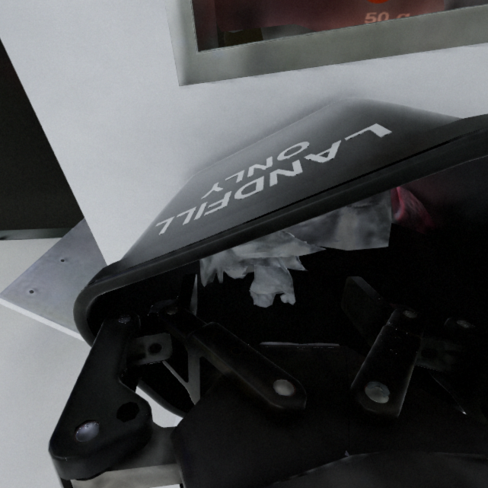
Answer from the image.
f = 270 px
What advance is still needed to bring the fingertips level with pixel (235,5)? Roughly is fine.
around 9 in
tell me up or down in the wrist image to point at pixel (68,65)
up
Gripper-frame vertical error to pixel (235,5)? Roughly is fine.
up 8 in
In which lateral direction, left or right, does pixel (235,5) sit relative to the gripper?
left
